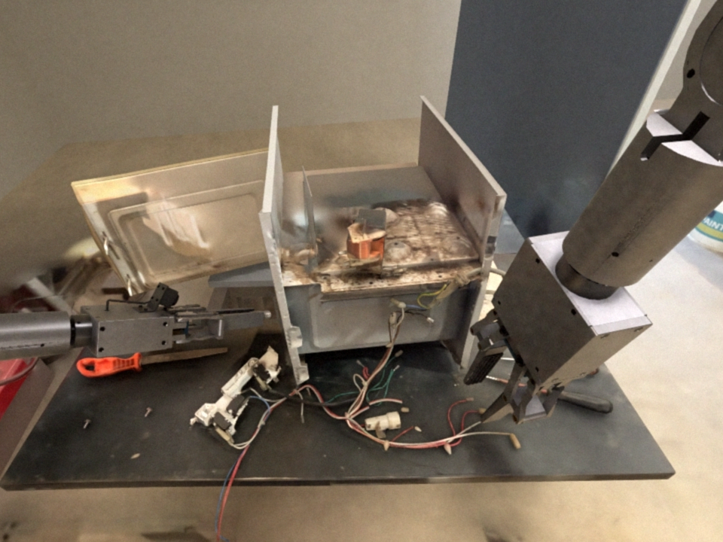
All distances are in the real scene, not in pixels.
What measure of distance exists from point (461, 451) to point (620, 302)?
0.354 meters

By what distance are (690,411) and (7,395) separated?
7.849ft

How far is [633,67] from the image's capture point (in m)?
1.119

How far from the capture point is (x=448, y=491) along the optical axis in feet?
4.003

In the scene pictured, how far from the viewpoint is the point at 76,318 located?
395 mm

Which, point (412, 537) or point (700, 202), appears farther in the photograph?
point (412, 537)

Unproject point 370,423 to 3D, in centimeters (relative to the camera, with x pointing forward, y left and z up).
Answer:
(53.4, -1.0, -21.2)

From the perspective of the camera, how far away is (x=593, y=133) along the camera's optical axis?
128.8cm

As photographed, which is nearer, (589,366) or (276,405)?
(589,366)

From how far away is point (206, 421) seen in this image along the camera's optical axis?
1.713ft

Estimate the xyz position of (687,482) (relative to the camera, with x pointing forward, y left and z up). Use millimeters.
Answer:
(1268, -1006, -659)

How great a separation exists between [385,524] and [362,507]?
0.081 m

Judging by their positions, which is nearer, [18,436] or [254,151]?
[254,151]

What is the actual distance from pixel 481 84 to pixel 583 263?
2.071 metres

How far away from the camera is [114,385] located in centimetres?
58.9

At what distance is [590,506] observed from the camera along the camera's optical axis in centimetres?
120.6

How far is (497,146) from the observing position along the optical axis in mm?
1908
